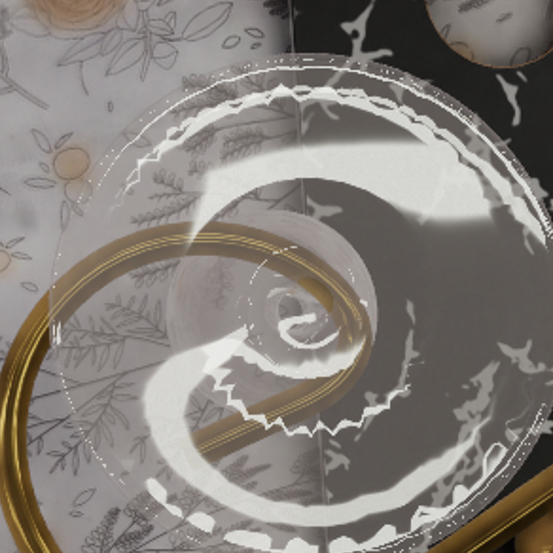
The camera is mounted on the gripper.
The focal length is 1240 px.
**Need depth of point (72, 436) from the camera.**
16.9 inches or so.

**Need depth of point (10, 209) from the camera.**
16.9 inches or so.

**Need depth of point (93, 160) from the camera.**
16.9 inches or so.

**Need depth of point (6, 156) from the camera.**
16.9 inches or so.

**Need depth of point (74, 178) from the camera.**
16.9 inches or so.

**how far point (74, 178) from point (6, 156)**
approx 1.0 inches

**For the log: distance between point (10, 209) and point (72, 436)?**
approx 3.2 inches

